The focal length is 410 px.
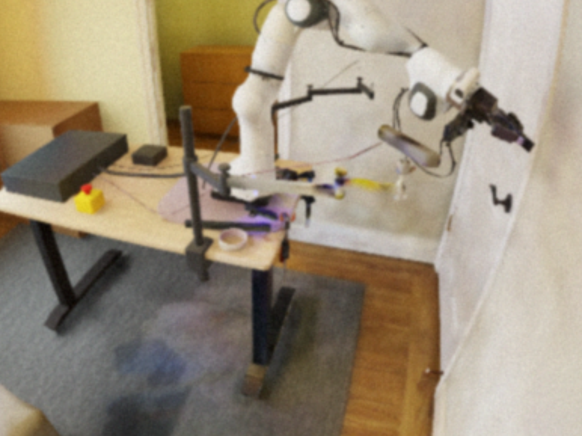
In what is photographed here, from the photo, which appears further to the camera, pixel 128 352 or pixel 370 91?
pixel 128 352

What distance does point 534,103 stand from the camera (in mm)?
1075

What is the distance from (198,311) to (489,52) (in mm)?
1870

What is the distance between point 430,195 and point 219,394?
148.7 centimetres

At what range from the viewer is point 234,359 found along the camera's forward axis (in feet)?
5.894

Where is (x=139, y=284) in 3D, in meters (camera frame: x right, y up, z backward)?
(-0.832, -0.374, -2.168)

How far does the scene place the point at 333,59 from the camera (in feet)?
6.370

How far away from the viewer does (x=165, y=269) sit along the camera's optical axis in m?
2.290

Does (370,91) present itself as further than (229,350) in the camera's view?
No

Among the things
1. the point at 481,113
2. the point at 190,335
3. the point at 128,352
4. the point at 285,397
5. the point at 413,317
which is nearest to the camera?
the point at 481,113

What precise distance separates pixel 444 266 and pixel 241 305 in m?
1.125

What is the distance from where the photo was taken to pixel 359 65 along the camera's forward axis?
1929mm

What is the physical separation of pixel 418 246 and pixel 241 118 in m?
1.576

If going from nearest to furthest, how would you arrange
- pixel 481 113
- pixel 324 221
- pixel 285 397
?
pixel 481 113 < pixel 285 397 < pixel 324 221

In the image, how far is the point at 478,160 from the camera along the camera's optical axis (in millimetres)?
1766

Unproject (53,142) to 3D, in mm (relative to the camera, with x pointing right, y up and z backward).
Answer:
(-1073, 342, -1644)

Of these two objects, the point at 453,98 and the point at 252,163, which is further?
the point at 252,163

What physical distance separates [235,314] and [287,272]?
425 millimetres

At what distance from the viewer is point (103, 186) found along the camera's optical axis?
1.497 m

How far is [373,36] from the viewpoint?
0.957m

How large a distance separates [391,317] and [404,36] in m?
1.471

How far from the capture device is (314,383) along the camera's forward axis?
170.8 cm

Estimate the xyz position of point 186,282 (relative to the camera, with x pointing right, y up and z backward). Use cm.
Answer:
(-57.1, -36.0, -220.7)
